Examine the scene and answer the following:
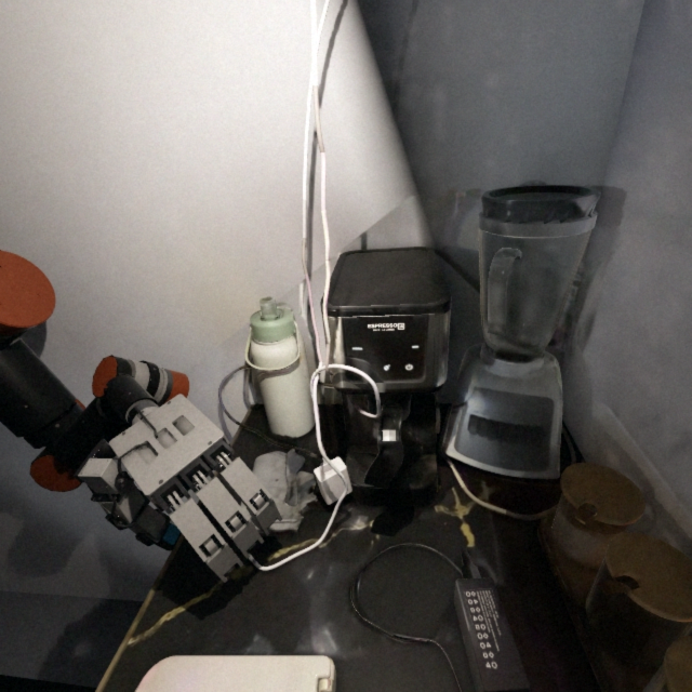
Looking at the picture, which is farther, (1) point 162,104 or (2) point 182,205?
(2) point 182,205

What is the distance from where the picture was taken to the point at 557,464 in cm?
52.1

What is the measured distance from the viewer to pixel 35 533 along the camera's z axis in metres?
1.19

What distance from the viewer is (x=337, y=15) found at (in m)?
0.48

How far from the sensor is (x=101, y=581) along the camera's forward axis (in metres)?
1.30

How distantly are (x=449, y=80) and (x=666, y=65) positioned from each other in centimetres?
23.9

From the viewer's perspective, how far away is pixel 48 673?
1.18 metres

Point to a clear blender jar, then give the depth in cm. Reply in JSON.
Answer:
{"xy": [514, 294], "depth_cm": 47.5}

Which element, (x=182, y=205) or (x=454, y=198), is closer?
(x=454, y=198)

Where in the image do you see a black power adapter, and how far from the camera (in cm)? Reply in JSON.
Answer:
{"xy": [498, 664], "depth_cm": 35.8}

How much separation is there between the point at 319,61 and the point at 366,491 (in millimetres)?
610

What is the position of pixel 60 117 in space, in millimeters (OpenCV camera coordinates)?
(-443, -354, 577)

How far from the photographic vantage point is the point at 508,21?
468 millimetres

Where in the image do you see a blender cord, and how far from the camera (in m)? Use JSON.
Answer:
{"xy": [553, 509], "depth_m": 0.515}

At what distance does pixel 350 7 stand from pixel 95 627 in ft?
6.04

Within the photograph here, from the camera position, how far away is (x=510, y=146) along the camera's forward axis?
0.53 m

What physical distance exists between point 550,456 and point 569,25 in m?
0.56

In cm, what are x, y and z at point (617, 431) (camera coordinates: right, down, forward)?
(37.8, 11.9, 51.7)

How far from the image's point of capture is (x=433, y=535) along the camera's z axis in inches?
20.61

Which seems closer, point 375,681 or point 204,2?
point 375,681
